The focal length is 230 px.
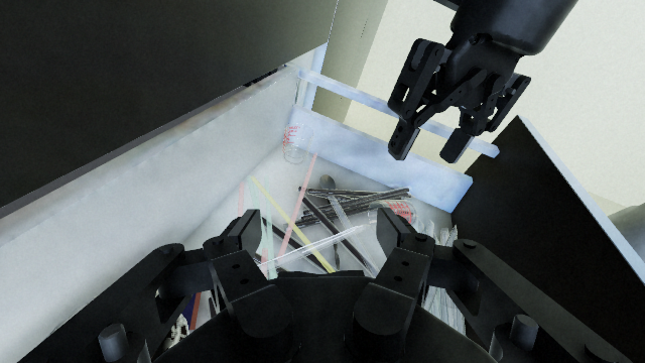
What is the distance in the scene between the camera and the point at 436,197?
1.256 feet

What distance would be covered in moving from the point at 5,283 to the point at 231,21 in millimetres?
177

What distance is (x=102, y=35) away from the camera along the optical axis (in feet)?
0.286

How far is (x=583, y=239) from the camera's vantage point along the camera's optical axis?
7.05 inches

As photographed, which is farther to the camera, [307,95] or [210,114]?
[307,95]

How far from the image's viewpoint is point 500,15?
16.7 centimetres

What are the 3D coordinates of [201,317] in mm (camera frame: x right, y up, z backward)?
(-103, -115, -199)

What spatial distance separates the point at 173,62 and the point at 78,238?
114 millimetres

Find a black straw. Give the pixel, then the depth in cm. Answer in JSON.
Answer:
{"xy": [346, 207], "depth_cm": 31.6}

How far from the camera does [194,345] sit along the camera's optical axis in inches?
2.25

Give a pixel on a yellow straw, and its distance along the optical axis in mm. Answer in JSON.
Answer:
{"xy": [274, 203], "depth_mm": 286}

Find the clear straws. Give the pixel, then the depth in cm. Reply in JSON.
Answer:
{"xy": [281, 262], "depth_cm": 21.4}

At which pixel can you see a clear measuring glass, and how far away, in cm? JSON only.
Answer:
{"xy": [296, 146], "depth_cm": 34.3}

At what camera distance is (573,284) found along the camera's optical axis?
0.172 meters

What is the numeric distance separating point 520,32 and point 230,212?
1.017ft

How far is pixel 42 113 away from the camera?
3.17 inches

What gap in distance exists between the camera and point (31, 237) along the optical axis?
0.112 meters

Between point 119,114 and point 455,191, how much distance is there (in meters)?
0.407

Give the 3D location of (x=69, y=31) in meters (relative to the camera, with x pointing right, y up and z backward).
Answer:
(-0.085, 0.050, -0.078)

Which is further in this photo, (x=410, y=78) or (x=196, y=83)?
(x=410, y=78)
